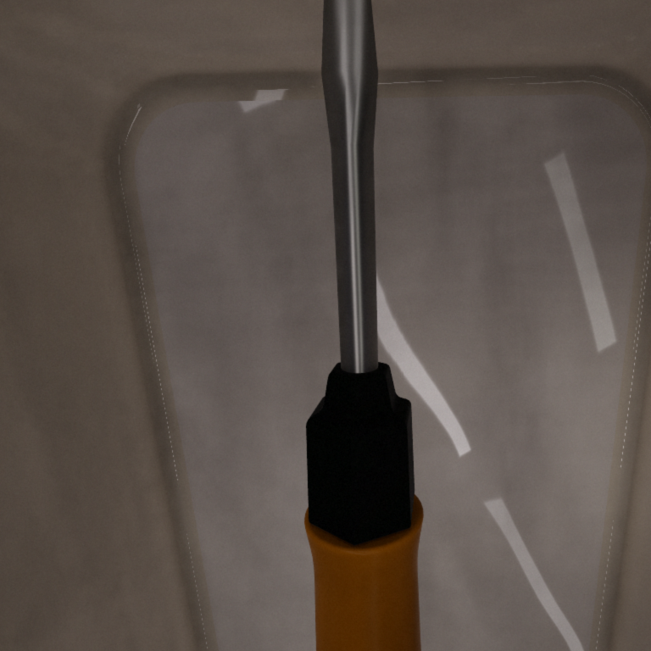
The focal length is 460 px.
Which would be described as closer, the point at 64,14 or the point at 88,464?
the point at 64,14

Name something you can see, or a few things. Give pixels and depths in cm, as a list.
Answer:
- yellow screwdriver (356, 544): 5.5 cm

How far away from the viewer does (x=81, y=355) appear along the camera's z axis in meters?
0.158

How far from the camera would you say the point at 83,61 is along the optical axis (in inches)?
5.47

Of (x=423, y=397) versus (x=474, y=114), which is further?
(x=423, y=397)

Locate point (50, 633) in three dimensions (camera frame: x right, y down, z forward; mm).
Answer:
(-75, 87, 143)

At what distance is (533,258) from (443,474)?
0.091 metres

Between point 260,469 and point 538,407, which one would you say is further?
point 260,469

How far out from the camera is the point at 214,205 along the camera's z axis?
6.71 inches

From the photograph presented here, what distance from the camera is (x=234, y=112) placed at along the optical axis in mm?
162

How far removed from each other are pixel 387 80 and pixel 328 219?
0.155ft

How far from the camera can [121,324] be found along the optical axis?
0.176 metres

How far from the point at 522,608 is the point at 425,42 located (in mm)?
218

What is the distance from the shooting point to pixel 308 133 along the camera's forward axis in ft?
0.522

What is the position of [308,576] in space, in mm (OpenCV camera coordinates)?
(-5, 110, 200)

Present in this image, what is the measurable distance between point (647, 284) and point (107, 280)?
18.4cm

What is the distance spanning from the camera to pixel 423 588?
192 millimetres

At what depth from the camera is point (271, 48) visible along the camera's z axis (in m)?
0.134
